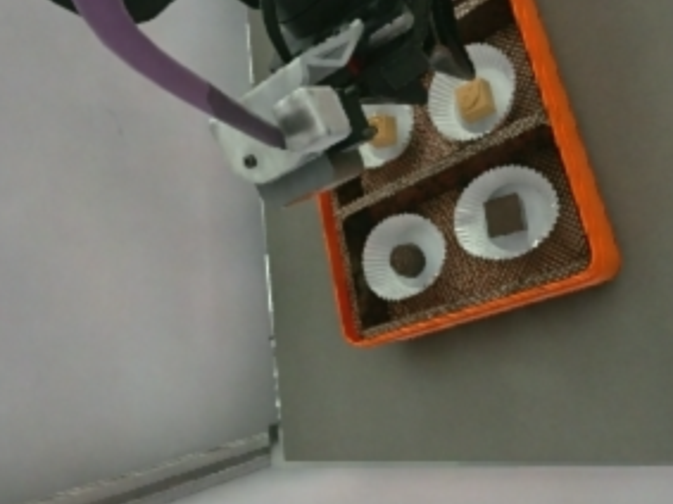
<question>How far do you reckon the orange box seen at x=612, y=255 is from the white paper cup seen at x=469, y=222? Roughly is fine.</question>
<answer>0.11 metres</answer>
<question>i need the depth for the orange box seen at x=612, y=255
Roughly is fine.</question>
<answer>0.28 metres</answer>
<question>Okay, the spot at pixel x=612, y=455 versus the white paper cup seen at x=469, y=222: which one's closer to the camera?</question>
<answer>the spot at pixel x=612, y=455</answer>
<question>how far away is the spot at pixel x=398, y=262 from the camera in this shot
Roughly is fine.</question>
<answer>0.39 metres</answer>
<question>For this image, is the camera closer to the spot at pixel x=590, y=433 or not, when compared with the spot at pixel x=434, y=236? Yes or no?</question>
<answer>yes</answer>
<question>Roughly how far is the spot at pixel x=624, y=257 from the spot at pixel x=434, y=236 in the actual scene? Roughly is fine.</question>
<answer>0.14 metres</answer>
